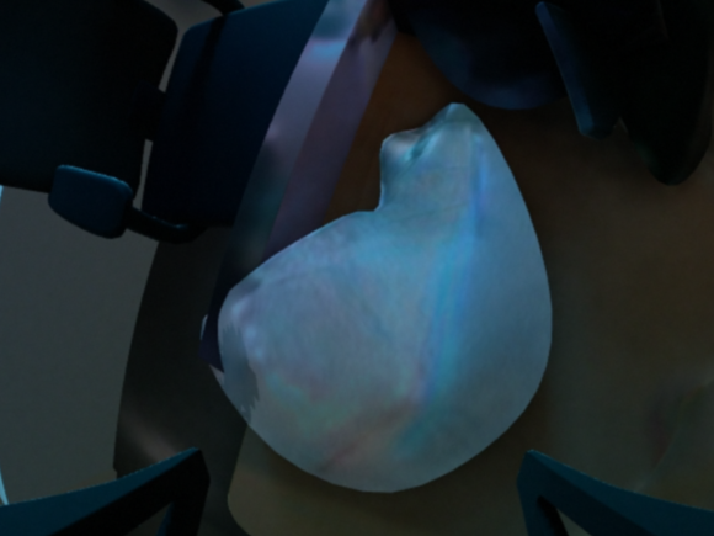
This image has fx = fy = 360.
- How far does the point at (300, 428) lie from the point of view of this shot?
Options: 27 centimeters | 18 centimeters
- 18 centimeters
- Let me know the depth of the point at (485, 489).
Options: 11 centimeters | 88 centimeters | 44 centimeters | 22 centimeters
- 22 centimeters
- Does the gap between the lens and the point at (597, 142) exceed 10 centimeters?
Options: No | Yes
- Yes
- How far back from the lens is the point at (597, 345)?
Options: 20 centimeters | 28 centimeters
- 20 centimeters
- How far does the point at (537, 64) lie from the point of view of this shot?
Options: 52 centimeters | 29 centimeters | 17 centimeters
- 17 centimeters
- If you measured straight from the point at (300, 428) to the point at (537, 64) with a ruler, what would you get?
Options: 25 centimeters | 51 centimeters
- 25 centimeters
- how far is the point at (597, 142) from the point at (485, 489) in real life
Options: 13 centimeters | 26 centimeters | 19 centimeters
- 26 centimeters
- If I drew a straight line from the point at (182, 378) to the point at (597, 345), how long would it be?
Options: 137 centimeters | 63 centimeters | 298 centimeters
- 137 centimeters
